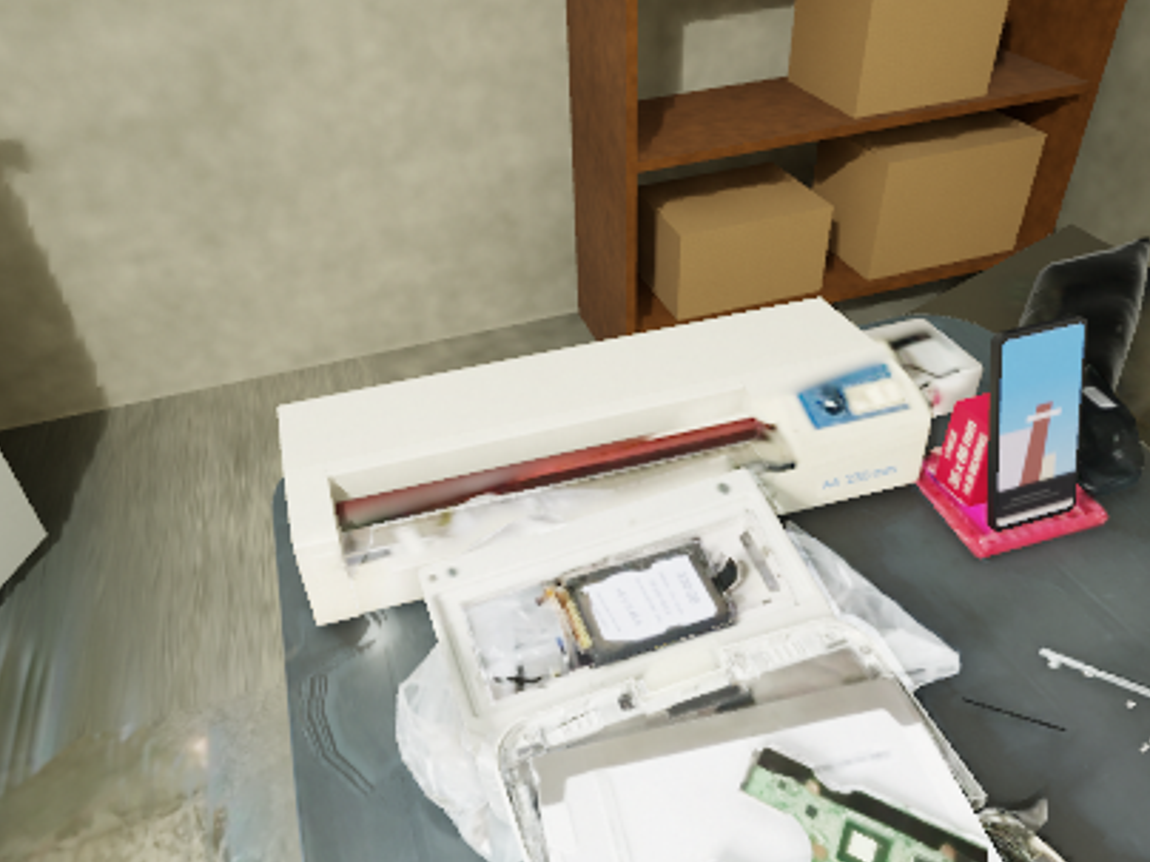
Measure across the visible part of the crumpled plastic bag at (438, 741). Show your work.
Real size ≈ 11.5 cm
Opposite edges: (412, 671), (479, 853)
Size in the image = √((479 − 412)² + (853 − 671)²) = 194 px
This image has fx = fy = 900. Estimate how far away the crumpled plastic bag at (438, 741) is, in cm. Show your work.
Depth = focal length × real size ÷ size in the image = 900 × 11.5 ÷ 194 = 53.4 cm
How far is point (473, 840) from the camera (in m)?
0.54
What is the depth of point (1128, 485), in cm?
75.7
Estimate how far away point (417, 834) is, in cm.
56.2
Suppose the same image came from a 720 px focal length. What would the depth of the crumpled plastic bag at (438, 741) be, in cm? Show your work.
Depth = focal length × real size ÷ size in the image = 720 × 11.5 ÷ 194 = 42.7 cm
